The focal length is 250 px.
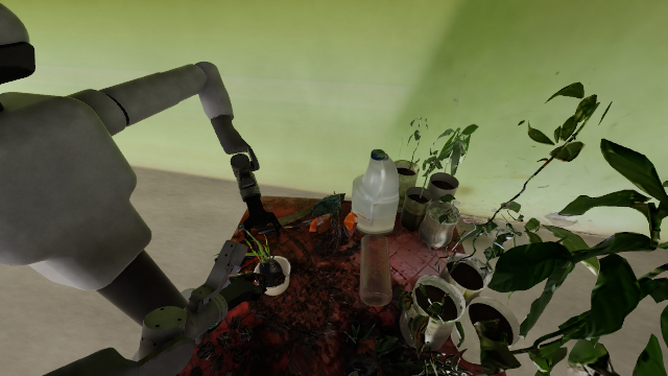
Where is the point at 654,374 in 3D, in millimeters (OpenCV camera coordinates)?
(307, 178, 237)

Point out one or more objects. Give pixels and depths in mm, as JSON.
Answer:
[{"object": "leafy potted plant", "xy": [618, 275], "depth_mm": 230}, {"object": "plastic planter", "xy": [464, 273], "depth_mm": 622}, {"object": "white plastic jug", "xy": [365, 196], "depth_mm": 770}, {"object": "clear plastic container", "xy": [372, 242], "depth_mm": 749}]

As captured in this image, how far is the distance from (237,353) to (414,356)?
1.374ft

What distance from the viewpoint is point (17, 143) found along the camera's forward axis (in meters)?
0.377

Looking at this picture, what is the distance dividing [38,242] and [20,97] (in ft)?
0.852

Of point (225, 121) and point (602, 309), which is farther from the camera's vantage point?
point (225, 121)

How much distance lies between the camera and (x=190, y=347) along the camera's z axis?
0.385 meters

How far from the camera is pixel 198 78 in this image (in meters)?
0.754

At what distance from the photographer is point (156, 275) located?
0.704 meters

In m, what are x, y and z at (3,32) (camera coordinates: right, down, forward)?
(-0.430, -0.202, 0.322)

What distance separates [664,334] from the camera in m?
0.258

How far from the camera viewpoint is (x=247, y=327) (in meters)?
0.627

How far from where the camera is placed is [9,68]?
349 mm

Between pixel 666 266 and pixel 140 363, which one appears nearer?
pixel 666 266

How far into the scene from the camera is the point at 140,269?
25.50 inches

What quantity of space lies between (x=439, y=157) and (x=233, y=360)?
2.558 feet

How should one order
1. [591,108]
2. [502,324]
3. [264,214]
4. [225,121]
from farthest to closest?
[225,121], [264,214], [502,324], [591,108]

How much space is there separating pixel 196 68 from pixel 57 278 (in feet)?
2.055
